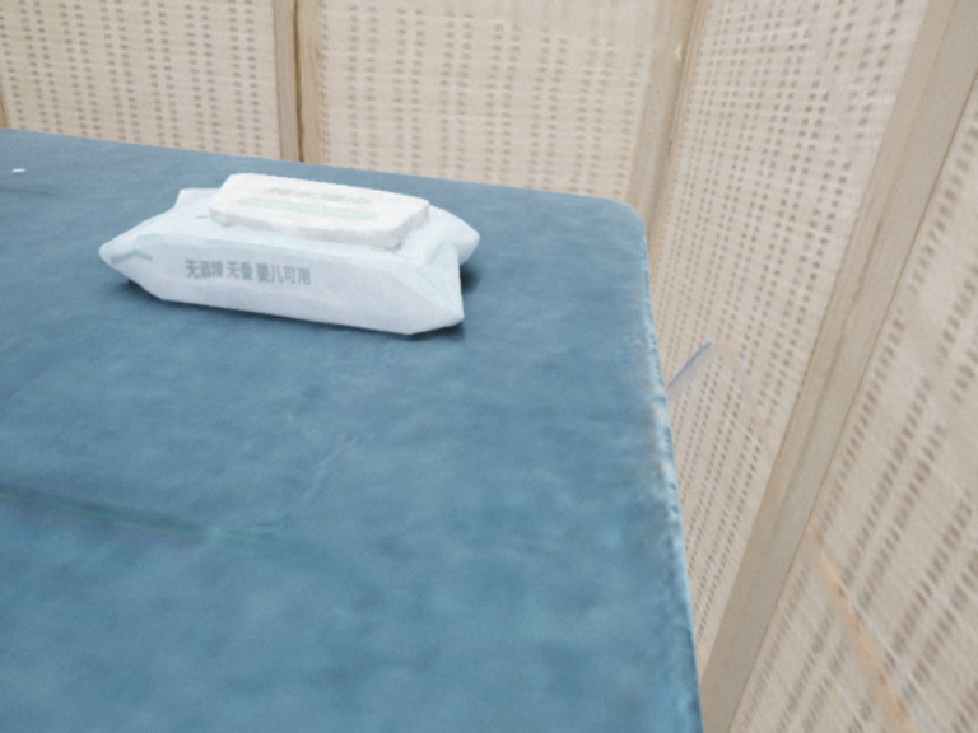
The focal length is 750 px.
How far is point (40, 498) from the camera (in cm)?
26.6
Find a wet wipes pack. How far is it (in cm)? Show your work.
Location: (245, 234)
Edge pixels: (137, 226), (459, 272)
Size in the image = √((459 - 137)² + (272 - 226)²) = 325 px
Actual size ≈ 18.0 cm
Distance from the camera = focal length × actual size / size in the image = 750 × 18.0 / 325 = 41.5 cm
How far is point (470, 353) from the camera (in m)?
0.383
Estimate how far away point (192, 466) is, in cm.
28.8
